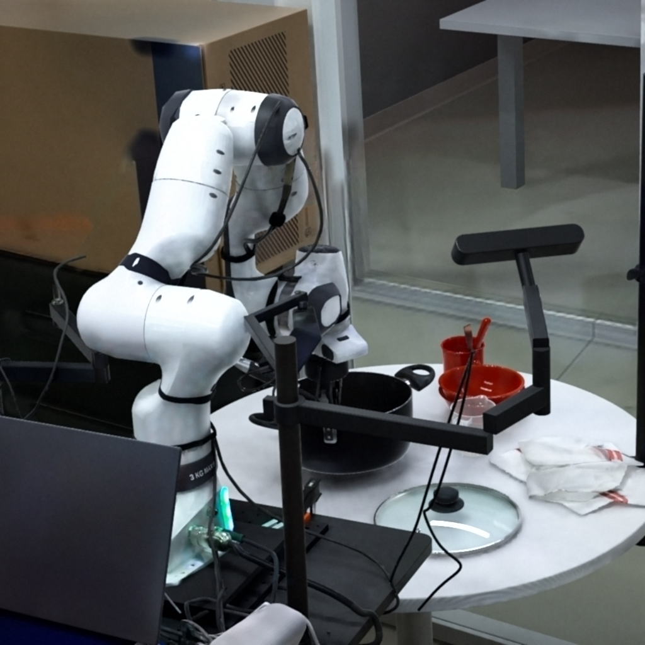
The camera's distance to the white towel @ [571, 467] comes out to 10.1 ft.
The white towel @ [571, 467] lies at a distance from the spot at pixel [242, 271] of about 2.2 ft.
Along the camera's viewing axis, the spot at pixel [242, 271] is 9.4 ft out.
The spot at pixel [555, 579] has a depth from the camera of 9.3 ft.
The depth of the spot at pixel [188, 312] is 8.0 ft.
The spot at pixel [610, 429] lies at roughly 10.9 ft from the camera.
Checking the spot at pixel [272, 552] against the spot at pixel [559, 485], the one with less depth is the spot at pixel [272, 552].
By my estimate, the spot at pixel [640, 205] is 9.7 ft from the camera.
